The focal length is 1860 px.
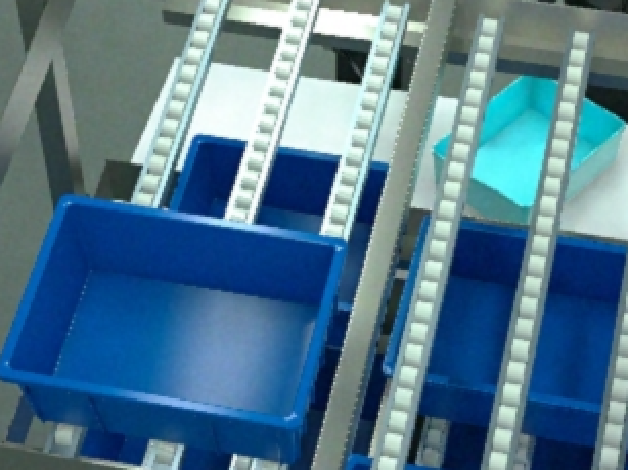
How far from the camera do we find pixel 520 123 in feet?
11.812

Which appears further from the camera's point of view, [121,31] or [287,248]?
[121,31]

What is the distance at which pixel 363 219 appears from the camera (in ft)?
10.598

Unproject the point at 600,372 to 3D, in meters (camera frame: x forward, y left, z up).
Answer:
(3.025, -0.468, -0.226)

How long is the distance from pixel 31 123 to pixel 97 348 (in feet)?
6.916

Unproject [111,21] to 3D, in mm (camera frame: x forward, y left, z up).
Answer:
(4834, 526, 556)

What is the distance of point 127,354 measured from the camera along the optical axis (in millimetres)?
2544

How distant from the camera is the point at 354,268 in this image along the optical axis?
3.185 meters

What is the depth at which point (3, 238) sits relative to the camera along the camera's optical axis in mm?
4318

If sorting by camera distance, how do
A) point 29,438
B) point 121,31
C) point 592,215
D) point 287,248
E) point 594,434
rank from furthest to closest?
1. point 121,31
2. point 29,438
3. point 592,215
4. point 594,434
5. point 287,248

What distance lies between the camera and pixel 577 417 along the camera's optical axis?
2881 millimetres

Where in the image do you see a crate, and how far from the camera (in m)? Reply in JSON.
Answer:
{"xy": [138, 278], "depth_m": 2.612}

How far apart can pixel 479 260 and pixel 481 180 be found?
42.7 cm

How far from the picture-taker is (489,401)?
2.911 meters

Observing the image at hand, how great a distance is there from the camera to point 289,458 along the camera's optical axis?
7.945ft

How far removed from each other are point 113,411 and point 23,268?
1.886 m

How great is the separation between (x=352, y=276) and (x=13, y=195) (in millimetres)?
1470

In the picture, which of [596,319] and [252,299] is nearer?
[252,299]
